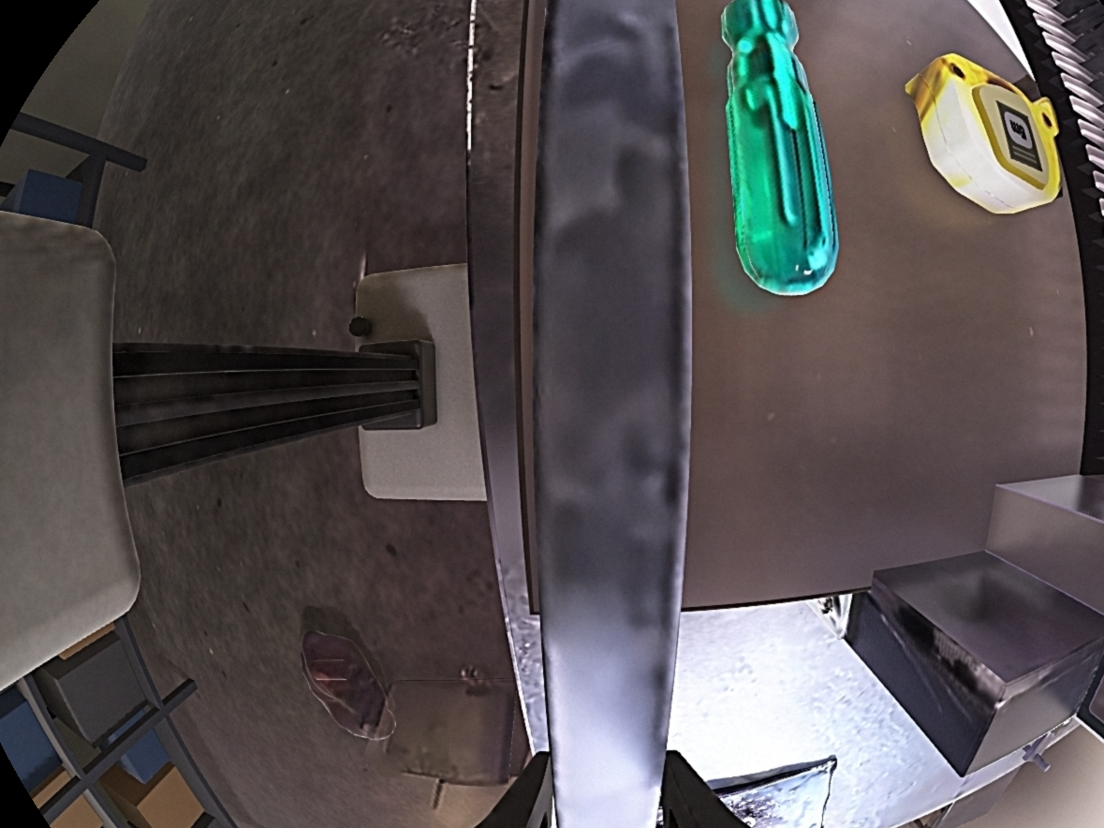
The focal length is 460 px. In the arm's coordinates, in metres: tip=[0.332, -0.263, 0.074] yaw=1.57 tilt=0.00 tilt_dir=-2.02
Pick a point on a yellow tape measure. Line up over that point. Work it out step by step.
Yellow tape measure: pixel (957, 105)
Going straight down, the gripper lands at: (603, 535)
Offset right in the picture ≈ 0.103 m
Offset up in the picture ≈ 0.179 m
Picture right, in the arm's axes = (cos(yaw), sin(yaw)) = (cos(1.57), sin(1.57)) = (0.001, 1.000)
Picture up, in the arm's axes = (-sin(yaw), cos(yaw)) = (-1.000, 0.001)
Move = offset right × picture right + offset up × picture up = 0.103 × (0.001, 1.000) + 0.179 × (-1.000, 0.001) = (-0.179, 0.103) m
New position = tip + move = (0.332, -0.263) + (-0.179, 0.103) = (0.153, -0.160) m
Length of the move = √((-0.179)² + 0.103²) = 0.207 m
Lined up to begin with (within 0.02 m)? 0.207 ≥ 0.02, so no
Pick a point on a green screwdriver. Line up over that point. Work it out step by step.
Green screwdriver: pixel (773, 121)
Going straight down, the gripper lands at: (603, 535)
Offset right in the picture ≈ 0.038 m
Offset up in the picture ≈ 0.154 m
Picture right, in the arm's axes = (cos(yaw), sin(yaw)) = (cos(1.57), sin(1.57)) = (0.001, 1.000)
Picture up, in the arm's axes = (-sin(yaw), cos(yaw)) = (-1.000, 0.001)
Move = offset right × picture right + offset up × picture up = 0.038 × (0.001, 1.000) + 0.154 × (-1.000, 0.001) = (-0.154, 0.038) m
New position = tip + move = (0.332, -0.263) + (-0.154, 0.038) = (0.178, -0.225) m
Length of the move = √((-0.154)² + 0.038²) = 0.159 m
Lined up to begin with (within 0.02 m)? 0.159 ≥ 0.02, so no
